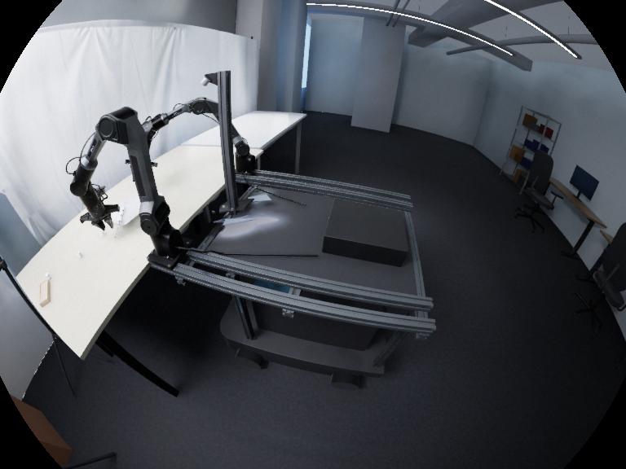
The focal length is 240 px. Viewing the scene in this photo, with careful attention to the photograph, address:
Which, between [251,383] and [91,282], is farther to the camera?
[251,383]

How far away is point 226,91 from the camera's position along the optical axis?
1.906ft

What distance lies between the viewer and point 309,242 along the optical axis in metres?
0.774

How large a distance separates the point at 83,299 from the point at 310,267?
731 mm

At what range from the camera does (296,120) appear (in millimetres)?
2159

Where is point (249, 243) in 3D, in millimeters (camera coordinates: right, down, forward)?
(-208, 28, 749)

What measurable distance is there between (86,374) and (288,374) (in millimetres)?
1281

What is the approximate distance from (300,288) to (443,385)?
1117mm

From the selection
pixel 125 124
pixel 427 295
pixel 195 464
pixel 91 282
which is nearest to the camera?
pixel 125 124

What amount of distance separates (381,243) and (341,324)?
36.1 centimetres

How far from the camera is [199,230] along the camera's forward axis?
1.849 m

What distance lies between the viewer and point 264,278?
631mm

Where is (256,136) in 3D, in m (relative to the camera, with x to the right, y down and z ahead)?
(-0.420, -0.729, 1.620)

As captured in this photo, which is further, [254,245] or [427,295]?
[427,295]

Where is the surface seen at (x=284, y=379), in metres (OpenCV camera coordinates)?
(-0.147, 0.737, 1.045)

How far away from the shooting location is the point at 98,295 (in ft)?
1.566

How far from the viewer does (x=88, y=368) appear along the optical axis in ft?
2.625

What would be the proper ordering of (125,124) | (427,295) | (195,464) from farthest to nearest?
1. (427,295)
2. (195,464)
3. (125,124)

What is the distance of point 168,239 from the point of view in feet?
1.869

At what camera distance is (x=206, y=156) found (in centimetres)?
129.6

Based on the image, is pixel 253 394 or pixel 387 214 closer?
pixel 387 214

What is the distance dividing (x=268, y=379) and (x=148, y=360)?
2.321ft

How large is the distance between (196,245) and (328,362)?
1.396 m
